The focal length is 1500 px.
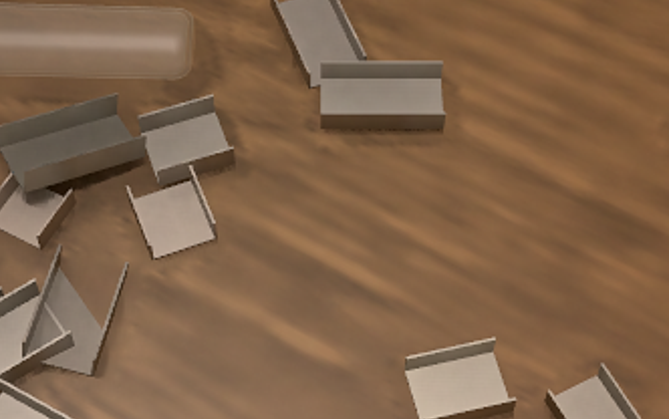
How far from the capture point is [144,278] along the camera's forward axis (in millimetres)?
252

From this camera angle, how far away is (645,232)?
0.258 meters

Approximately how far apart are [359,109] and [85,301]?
6.0 centimetres

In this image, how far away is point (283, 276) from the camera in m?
0.253

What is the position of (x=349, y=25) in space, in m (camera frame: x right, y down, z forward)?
(0.003, -0.034, 0.274)

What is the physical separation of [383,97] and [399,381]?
2.18 inches

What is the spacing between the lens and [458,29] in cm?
28.0

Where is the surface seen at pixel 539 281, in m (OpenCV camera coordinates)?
(0.034, 0.012, 0.253)

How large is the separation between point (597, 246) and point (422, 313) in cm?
3.3

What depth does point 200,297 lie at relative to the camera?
9.87 inches

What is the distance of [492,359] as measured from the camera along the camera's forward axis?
0.244 meters

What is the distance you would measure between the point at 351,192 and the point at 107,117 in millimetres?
46

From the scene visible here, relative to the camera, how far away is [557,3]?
0.284m

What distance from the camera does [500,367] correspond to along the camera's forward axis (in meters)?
0.245
